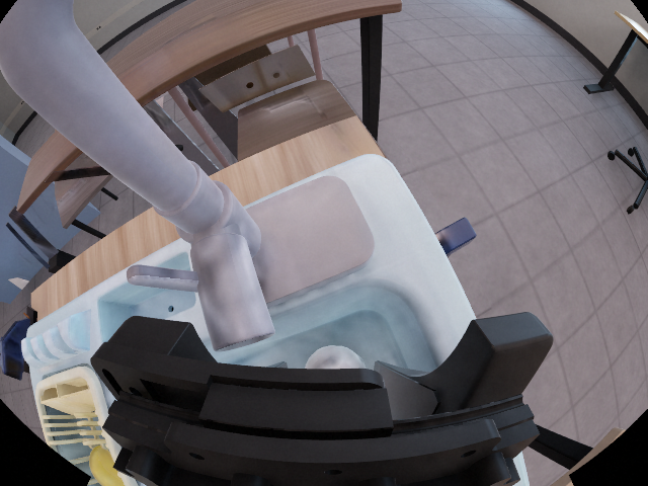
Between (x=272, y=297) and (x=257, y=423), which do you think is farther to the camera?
(x=272, y=297)

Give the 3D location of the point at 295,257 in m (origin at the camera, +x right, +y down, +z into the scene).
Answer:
(-0.014, 0.007, 0.129)

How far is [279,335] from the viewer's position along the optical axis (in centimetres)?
16.4

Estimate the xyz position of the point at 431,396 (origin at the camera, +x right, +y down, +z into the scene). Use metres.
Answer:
(0.032, 0.045, 0.066)

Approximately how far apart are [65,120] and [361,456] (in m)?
0.079

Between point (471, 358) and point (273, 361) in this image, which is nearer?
point (471, 358)

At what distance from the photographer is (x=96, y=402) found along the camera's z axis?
0.114 metres

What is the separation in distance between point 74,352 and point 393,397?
226mm

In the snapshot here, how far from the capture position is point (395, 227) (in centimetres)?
13.9

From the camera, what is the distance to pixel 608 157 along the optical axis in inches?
36.45

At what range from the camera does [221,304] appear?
3.24 inches

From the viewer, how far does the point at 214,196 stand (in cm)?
8.9

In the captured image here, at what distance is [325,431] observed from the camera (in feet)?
0.103

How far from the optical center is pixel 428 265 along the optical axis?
130 millimetres

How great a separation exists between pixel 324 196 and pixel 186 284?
81mm

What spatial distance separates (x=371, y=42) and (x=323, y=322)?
26.94 inches

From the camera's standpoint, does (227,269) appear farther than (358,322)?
No

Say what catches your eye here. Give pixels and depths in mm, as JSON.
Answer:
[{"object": "yellow dish rack", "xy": [62, 387], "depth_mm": 126}, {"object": "gray toy faucet spout", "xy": [113, 114], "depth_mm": 42}]
